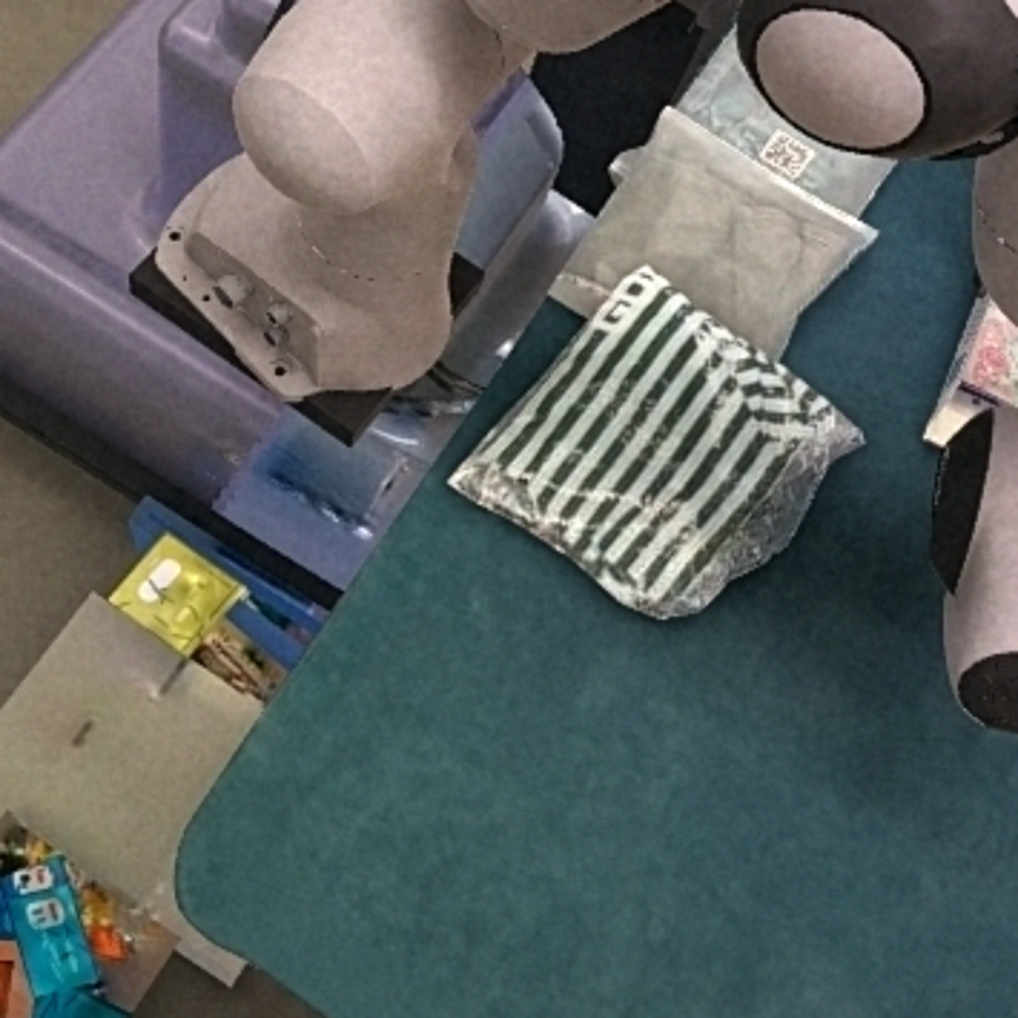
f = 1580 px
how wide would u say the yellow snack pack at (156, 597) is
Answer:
0.10 m.
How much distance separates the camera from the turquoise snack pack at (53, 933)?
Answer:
1.46 m.
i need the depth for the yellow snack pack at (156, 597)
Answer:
1.59 m.
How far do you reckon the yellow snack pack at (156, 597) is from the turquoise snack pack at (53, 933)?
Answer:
0.33 m.
